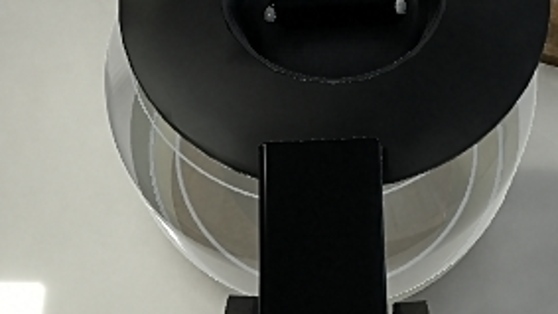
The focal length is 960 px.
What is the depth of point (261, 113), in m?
0.204
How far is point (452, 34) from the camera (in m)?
0.210
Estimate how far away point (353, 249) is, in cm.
19.2
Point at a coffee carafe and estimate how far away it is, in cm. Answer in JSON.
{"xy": [292, 111], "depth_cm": 20.4}
